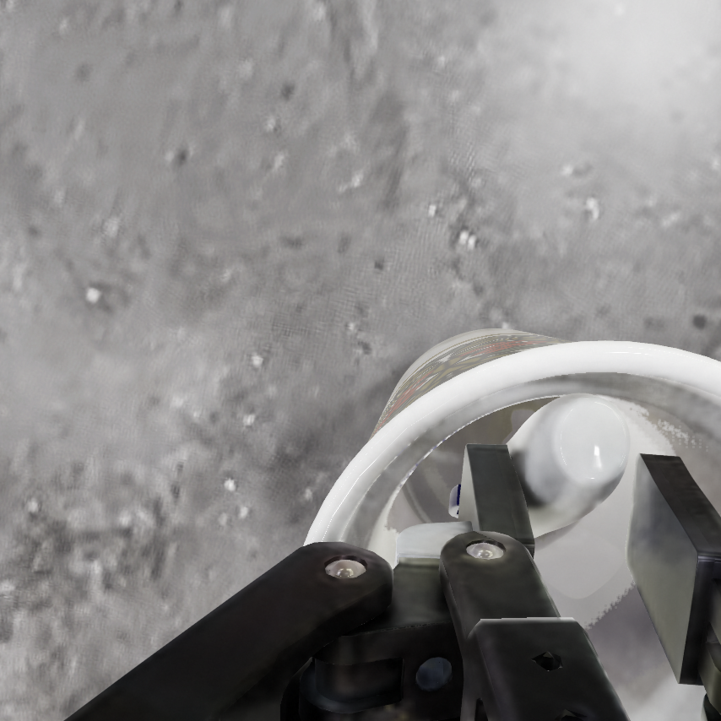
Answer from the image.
What distance is pixel (685, 410) from the camera at in centimetres? Return JSON. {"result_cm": 15.2}
How far is it from pixel (622, 366) over to pixel (341, 708) in centimetres? Return JSON. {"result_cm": 5.9}
Estimate the real-world distance between pixel (330, 715) and pixel (615, 431). Answer in centimetres. Return JSON. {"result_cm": 5.4}
Could you estimate how far pixel (247, 277) is from the camera in centimetres? Return JSON. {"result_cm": 28.2}
What distance is pixel (330, 715) from the camera at in centimetres? Return JSON. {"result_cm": 12.1}
Quick check: how far is pixel (247, 277) from pixel (685, 410) in centimetres? Return JSON. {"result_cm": 15.8}
